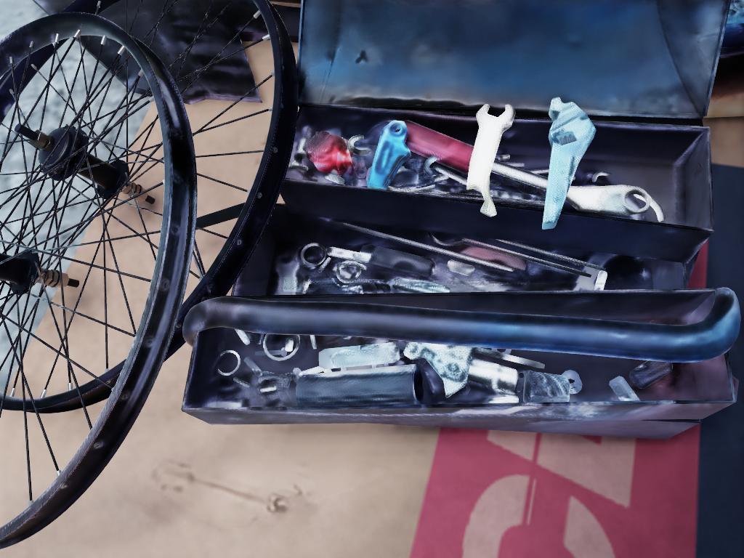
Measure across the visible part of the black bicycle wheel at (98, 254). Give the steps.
Real span ≈ 40.6 cm
Opposite edges: (98, 15), (98, 475)
Span in pixels = 475 - 15 = 460 px
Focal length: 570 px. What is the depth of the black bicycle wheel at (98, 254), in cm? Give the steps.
Distance from the camera = focal length * real span / span in pixels = 570 * 40.6 / 460 = 50.3 cm
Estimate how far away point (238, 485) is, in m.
0.533
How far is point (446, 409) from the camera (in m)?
0.397
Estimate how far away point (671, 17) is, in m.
0.469
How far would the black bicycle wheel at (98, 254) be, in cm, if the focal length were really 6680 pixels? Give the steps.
Distance from the camera = focal length * real span / span in pixels = 6680 * 40.6 / 460 = 589.6 cm
